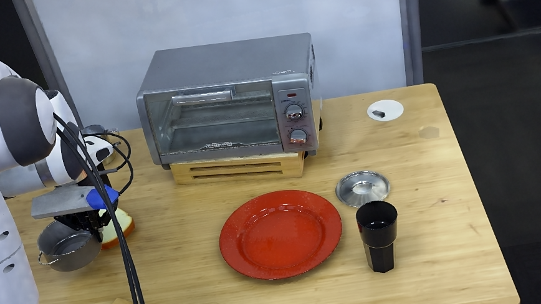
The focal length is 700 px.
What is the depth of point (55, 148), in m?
1.17
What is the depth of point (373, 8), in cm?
194.3
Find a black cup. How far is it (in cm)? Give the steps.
Pixel: (374, 232)
Edge pixels: (376, 200), (376, 272)
Size in the image = 272 - 200 = 72 px
Actual size ≈ 14.2 cm
Depth = focal length * actual size / size in the image = 700 * 14.2 / 72 = 138.1 cm
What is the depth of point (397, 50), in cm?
202.2
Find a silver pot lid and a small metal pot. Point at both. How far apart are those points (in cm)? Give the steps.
Silver pot lid: pixel (362, 184), depth ≈ 156.3 cm
Small metal pot: pixel (59, 253), depth ≈ 146.1 cm
Gap in the image plane ≈ 65.2 cm
Depth gap = 156.3 - 146.1 = 10.2 cm
Distance = sqrt(gap in the image plane^2 + depth gap^2) = sqrt(65.2^2 + 10.2^2) = 66.0 cm
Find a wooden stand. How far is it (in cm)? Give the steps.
Pixel: (182, 174)
Edge pixels: (172, 172), (303, 163)
Size in the image = sqrt((303 - 172)^2 + (172 - 163)^2) = 131 px
Actual size ≈ 30.9 cm
Depth = focal length * actual size / size in the image = 700 * 30.9 / 131 = 165.1 cm
